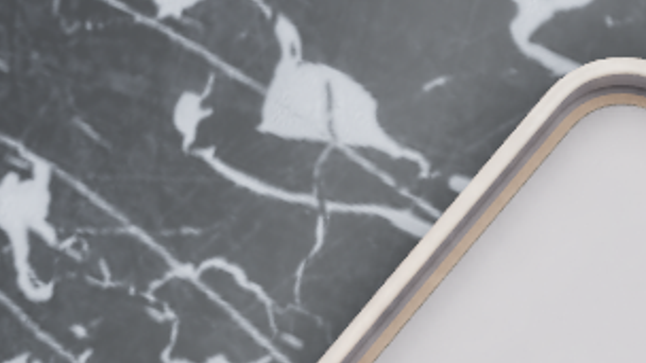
### How far away does point (345, 164) sit from the point where this was shot?
71.7 centimetres.

### How far does point (343, 26) lie from the point of view of this shot?
72.3 centimetres.

### If I'm looking through this camera, how far away is point (341, 134)?
71.8 centimetres.

### Please estimate how far point (94, 1) lies from point (545, 194).
7.7 centimetres.

